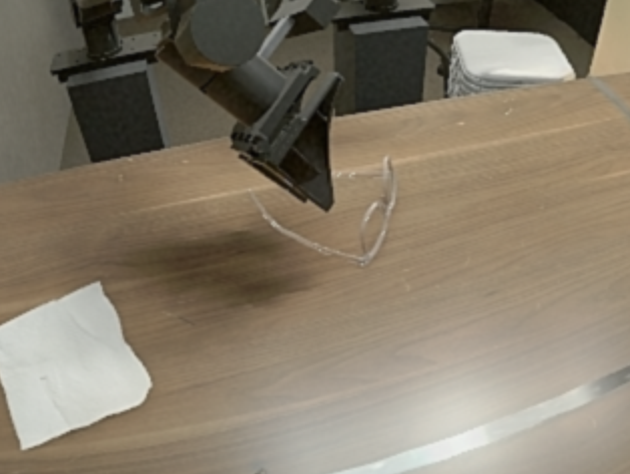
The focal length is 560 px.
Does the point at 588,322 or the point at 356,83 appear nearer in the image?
the point at 588,322

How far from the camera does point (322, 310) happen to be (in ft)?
1.770

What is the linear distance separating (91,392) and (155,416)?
0.223 feet

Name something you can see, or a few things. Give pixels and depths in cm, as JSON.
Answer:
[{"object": "clear glasses", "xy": [370, 244], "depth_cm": 56.9}, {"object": "white tissue", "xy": [75, 366], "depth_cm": 50.0}]

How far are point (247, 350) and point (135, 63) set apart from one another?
597mm

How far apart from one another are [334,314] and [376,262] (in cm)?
7.7

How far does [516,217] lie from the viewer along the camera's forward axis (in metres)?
0.608

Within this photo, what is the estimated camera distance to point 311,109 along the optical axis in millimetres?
462

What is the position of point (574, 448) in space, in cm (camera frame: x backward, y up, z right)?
(-42.1, -18.5, 21.5)

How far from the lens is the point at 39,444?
1.460 ft

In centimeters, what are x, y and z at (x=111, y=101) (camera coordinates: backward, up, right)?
(-89.4, 22.2, -34.7)

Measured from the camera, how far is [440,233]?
1.964 ft

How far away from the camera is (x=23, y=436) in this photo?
0.447m

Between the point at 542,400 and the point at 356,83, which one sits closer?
the point at 542,400

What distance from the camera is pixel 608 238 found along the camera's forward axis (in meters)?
0.578

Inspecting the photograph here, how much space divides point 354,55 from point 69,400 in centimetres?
73.7

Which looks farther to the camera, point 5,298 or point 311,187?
point 5,298

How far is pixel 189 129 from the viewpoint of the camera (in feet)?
7.269
